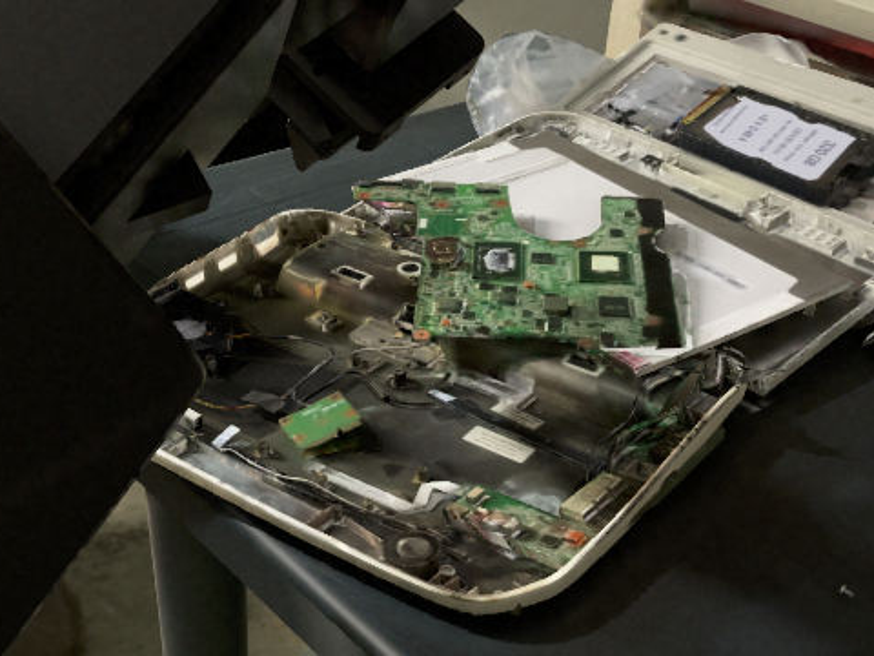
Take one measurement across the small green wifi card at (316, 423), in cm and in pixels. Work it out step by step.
Actual size ≈ 3.1 cm
Endpoints: (289, 437), (352, 406)
Size in the image = √((352 − 289)² + (437 − 406)²) = 70 px
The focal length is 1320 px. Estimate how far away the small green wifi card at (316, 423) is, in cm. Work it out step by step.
Depth = focal length × actual size / size in the image = 1320 × 3.1 / 70 = 58.5 cm
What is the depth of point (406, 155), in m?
0.884
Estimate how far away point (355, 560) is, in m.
0.504
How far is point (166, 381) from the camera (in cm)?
28.4
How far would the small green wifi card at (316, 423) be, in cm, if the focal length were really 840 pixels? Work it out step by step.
Depth = focal length × actual size / size in the image = 840 × 3.1 / 70 = 37.2 cm
